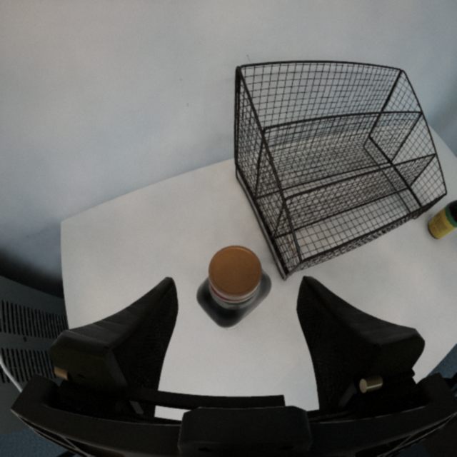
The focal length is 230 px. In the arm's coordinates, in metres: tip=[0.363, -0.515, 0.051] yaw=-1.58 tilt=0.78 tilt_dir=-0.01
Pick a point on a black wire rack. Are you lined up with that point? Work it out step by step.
Black wire rack: pixel (238, 79)
Spot straight below the gripper: (237, 296)
Offset right in the picture ≈ 0.005 m
Offset up in the picture ≈ 0.270 m
Picture right, in the arm's axes = (cos(yaw), sin(yaw)) = (cos(-1.58), sin(-1.58)) = (-0.009, -1.000)
Picture up, in the arm's axes = (-sin(yaw), cos(yaw)) = (1.000, -0.009)
Move = offset right × picture right + offset up × picture up = 0.005 × (-0.009, -1.000) + 0.270 × (1.000, -0.009) = (0.270, -0.007) m
Goal = tip + move = (0.363, -0.515) + (0.270, -0.007) = (0.633, -0.522) m
Distance to move = √(0.270² + (-0.007)²) = 0.270 m
Lined up (within 0.02 m)? 0.270 ≥ 0.02, so no
